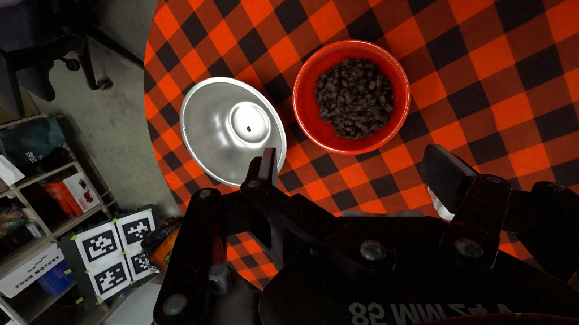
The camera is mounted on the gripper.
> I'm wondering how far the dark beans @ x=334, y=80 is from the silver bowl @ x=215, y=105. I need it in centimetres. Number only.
22.4
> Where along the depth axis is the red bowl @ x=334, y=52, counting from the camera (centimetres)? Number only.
36.6
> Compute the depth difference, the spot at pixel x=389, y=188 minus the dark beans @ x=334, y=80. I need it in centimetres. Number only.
8.0
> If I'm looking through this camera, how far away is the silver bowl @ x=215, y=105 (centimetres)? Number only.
48.7
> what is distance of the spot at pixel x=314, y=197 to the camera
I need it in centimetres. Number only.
53.5
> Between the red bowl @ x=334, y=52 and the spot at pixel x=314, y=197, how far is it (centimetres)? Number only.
27.9
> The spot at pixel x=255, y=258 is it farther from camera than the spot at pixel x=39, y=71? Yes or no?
No
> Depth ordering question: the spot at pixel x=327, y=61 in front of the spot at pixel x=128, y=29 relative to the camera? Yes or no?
Yes
